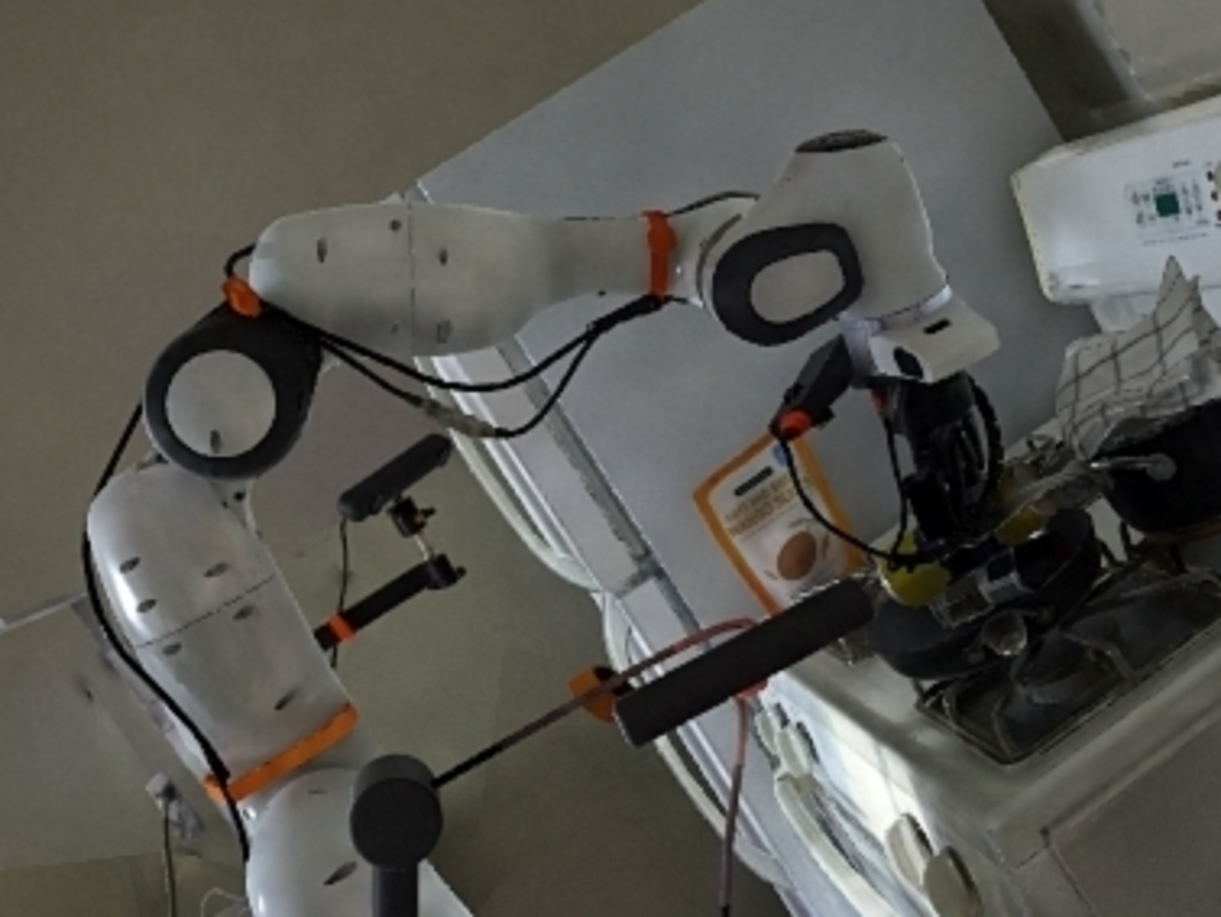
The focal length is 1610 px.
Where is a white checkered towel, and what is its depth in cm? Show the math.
Position in the image: (1093, 380)
Edges: (1055, 394), (1213, 317)
Size in the image = sqrt((1213 - 1055)^2 + (394 - 317)^2) = 176 px
Physical size: about 13.7 cm
Distance from the camera = focal length * physical size / size in the image = 1610 * 13.7 / 176 = 125.3 cm
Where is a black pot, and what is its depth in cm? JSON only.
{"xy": [1212, 445], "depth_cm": 119.6}
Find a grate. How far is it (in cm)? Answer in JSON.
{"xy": [1057, 733], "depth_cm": 114.8}
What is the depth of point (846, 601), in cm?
79.0
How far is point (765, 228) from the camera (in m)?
1.156
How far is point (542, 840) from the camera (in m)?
2.939
